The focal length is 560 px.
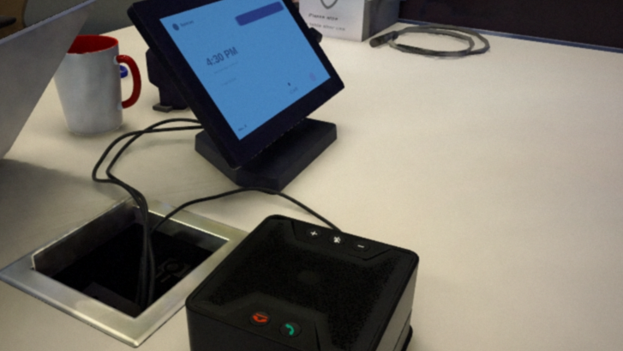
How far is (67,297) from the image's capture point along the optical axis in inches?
17.14

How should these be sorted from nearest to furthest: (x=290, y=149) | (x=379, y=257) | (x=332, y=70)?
1. (x=379, y=257)
2. (x=290, y=149)
3. (x=332, y=70)

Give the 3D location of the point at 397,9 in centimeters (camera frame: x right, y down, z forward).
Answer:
(19.5, -37.7, 127.5)

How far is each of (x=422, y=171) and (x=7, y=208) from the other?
0.442 metres

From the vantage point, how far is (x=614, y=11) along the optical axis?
1.090 m

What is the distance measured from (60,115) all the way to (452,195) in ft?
1.746

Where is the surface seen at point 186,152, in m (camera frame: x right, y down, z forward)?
(-0.151, -0.028, 0.672)

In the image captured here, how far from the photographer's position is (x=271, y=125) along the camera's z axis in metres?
0.587

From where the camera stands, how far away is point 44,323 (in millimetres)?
413

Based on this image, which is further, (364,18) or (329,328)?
(364,18)

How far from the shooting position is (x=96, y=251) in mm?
531

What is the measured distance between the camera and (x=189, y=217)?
1.775 feet

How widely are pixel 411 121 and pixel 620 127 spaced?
285mm

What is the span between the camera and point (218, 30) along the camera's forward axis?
582mm

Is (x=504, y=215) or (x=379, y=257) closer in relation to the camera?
(x=379, y=257)

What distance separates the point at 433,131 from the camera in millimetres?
744

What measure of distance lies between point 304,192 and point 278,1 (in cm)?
25.6
